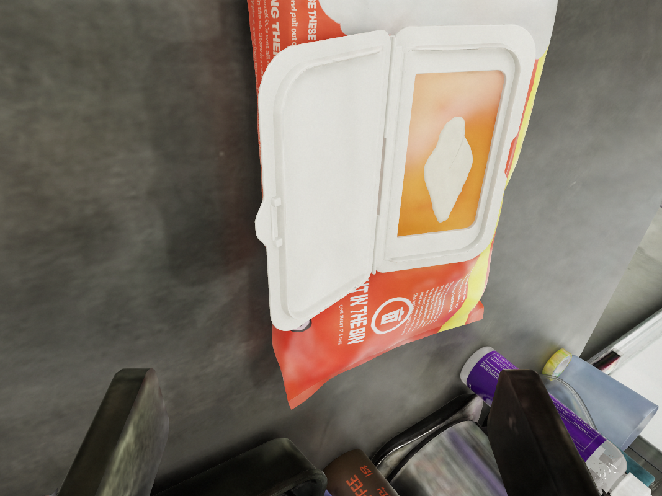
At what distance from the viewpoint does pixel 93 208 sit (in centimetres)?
19.2

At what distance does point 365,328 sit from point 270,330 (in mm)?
65

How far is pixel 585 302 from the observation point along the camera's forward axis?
639 millimetres

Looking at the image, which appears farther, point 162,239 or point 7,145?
point 162,239

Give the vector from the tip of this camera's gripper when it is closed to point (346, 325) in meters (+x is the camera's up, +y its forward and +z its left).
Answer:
(-0.013, 0.138, -0.009)

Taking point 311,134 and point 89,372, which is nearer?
point 311,134

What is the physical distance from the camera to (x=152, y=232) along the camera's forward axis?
212 millimetres

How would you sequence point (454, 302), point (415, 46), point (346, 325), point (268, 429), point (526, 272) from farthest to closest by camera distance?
point (526, 272) > point (268, 429) > point (454, 302) > point (346, 325) > point (415, 46)

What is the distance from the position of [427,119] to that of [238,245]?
0.108 metres

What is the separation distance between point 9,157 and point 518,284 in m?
0.432

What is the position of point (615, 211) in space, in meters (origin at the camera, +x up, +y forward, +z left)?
(0.040, 0.534, -0.307)

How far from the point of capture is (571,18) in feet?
1.024

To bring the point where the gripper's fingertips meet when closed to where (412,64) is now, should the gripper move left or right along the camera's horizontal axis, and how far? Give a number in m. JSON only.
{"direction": "right", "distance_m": 0.031}

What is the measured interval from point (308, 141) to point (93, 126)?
0.079m

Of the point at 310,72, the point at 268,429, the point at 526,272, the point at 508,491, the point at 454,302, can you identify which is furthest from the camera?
the point at 526,272

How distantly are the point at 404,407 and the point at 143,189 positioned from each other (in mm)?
351

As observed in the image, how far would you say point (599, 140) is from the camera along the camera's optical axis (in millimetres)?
423

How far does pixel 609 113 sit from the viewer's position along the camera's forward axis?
1.343ft

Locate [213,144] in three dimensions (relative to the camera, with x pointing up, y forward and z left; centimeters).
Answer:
(4.4, 20.8, 5.0)

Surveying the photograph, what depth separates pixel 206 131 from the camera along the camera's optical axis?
0.203 metres

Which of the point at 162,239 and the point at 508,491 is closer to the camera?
the point at 508,491

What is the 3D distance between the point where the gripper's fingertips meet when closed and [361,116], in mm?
102

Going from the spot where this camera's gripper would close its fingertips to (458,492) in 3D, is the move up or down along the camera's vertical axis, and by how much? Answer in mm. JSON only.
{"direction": "down", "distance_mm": 198}

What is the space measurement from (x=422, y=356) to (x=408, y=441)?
0.341ft

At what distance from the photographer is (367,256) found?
8.84 inches

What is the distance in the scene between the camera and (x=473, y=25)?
185 millimetres

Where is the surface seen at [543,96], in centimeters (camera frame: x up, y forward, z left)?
(10.4, 33.8, -14.6)
